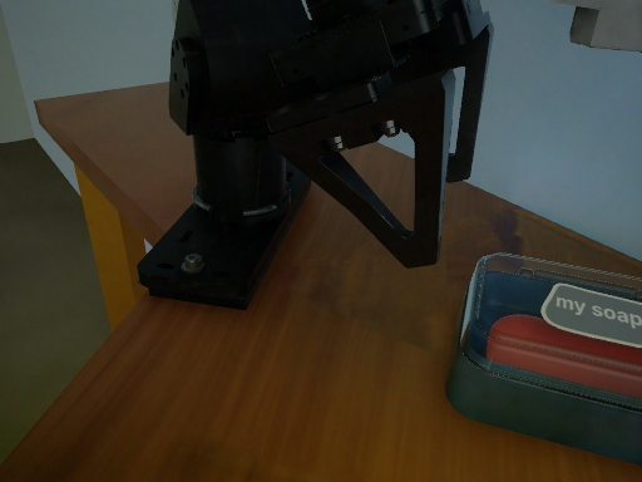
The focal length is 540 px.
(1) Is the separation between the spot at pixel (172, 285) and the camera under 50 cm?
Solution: yes
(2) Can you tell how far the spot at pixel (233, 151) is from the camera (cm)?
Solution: 33.9 cm
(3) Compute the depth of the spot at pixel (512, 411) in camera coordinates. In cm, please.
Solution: 24.7 cm
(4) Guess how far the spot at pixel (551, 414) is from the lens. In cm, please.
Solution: 24.1 cm
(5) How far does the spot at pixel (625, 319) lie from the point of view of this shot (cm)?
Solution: 24.8 cm
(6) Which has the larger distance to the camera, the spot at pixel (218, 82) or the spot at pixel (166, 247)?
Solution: the spot at pixel (166, 247)
